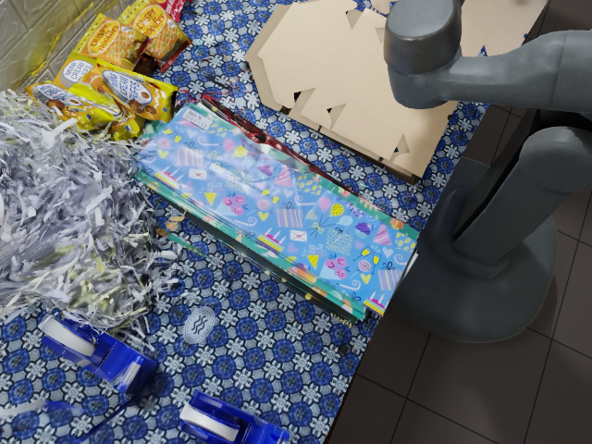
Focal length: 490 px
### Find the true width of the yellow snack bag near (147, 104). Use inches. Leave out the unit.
2.7

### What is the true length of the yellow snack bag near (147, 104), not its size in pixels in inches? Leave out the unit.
5.7

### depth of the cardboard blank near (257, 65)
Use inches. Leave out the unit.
40.2

